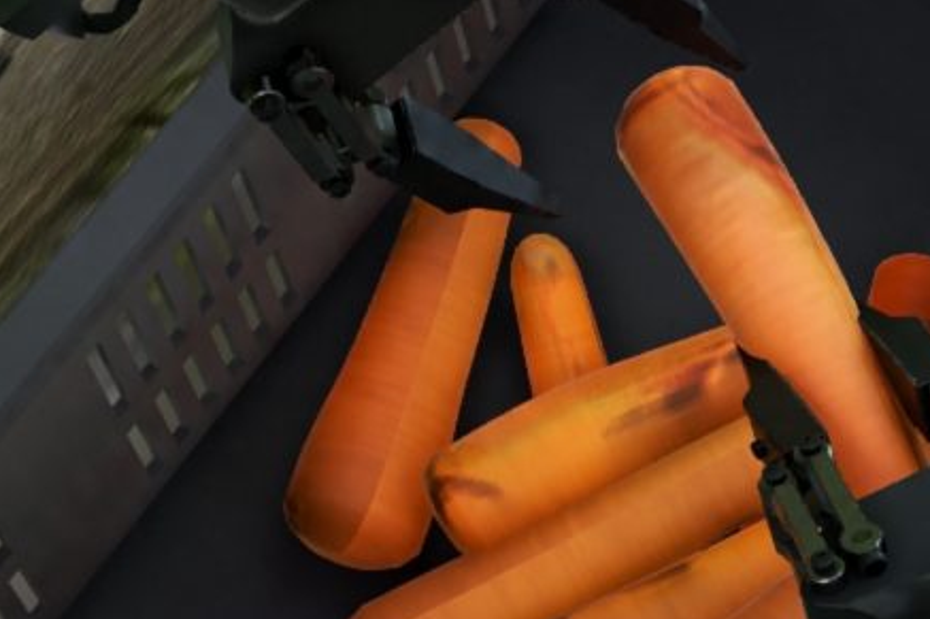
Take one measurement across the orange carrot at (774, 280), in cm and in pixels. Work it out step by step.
Physical size ≈ 3.3 cm
Endpoints: (721, 314), (827, 248)
Size in pixels = √((827 − 721)² + (314 − 248)²) = 125 px
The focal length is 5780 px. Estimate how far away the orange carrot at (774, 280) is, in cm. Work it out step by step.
Depth = focal length × physical size ÷ size in pixels = 5780 × 3.3 ÷ 125 = 152.6 cm
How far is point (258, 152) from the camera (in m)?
1.675
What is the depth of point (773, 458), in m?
1.509
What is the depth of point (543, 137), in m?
1.832
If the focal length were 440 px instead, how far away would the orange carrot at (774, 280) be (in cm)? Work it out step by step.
Depth = focal length × physical size ÷ size in pixels = 440 × 3.3 ÷ 125 = 11.6 cm
